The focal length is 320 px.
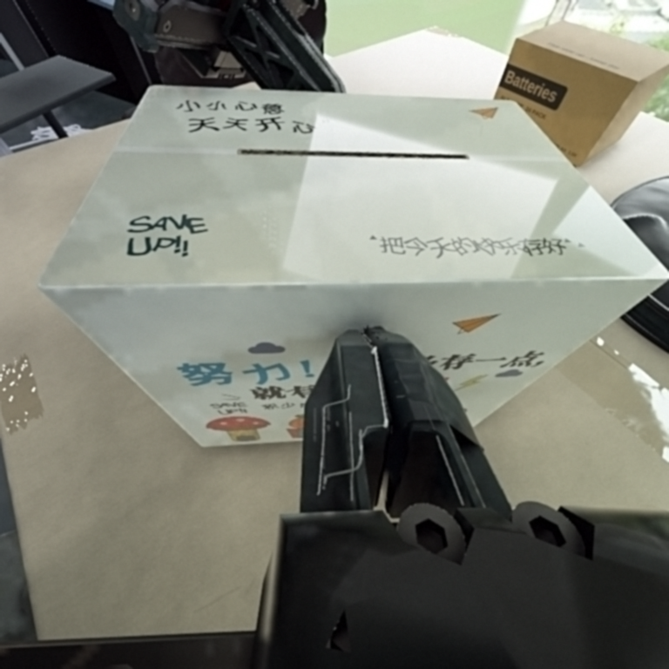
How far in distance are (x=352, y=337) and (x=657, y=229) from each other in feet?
1.083

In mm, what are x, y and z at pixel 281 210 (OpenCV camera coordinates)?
(-16, -38, 99)

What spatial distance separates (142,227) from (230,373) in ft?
0.181

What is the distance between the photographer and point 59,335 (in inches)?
9.96

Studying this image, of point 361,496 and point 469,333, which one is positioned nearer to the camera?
point 361,496

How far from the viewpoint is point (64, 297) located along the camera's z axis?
3.14 inches

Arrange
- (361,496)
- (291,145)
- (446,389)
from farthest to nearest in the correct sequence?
(291,145)
(446,389)
(361,496)

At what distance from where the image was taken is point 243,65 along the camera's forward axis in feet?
0.523

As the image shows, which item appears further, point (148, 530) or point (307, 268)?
point (148, 530)

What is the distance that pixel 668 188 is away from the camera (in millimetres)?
298

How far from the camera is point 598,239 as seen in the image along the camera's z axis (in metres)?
0.101

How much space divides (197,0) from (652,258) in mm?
196

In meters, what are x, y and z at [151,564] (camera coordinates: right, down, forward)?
(-0.101, 0.127, 0.178)

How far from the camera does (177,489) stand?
19.7cm

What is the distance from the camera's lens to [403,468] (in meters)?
0.061

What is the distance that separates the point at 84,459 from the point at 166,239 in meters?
0.195

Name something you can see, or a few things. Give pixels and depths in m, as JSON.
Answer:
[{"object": "white box", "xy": [198, 283], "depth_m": 0.081}]

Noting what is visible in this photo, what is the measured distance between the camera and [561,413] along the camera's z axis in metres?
0.223
